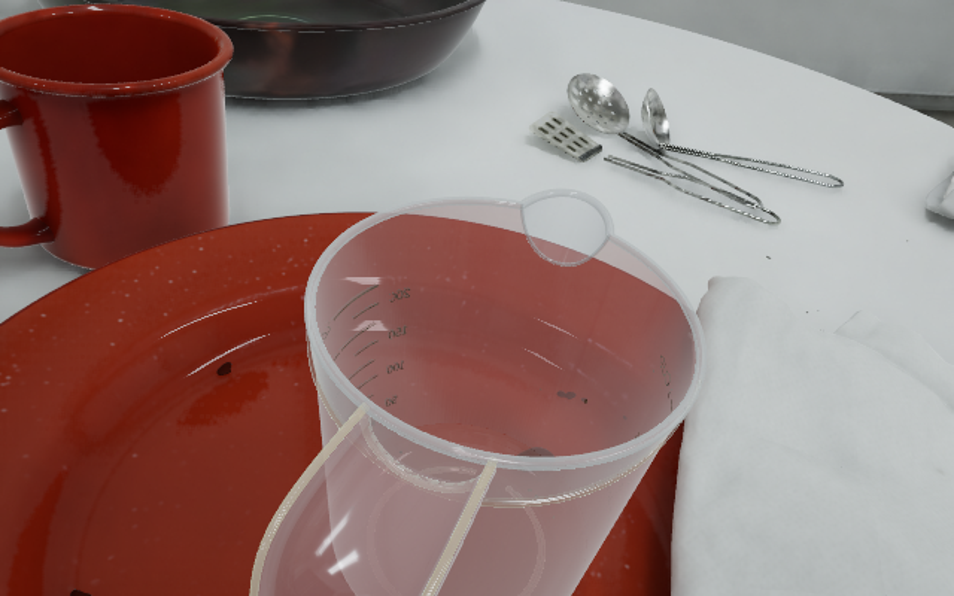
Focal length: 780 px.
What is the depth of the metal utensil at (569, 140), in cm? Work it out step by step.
Real size ≈ 4.1 cm
Edge pixels: (538, 119), (594, 156)
Size in pixels = √((594 − 538)² + (156 − 119)²) = 67 px
Depth = focal length × real size ÷ size in pixels = 780 × 4.1 ÷ 67 = 47.7 cm
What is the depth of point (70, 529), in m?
0.207
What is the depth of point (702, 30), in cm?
101.8
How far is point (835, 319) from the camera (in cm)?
35.2
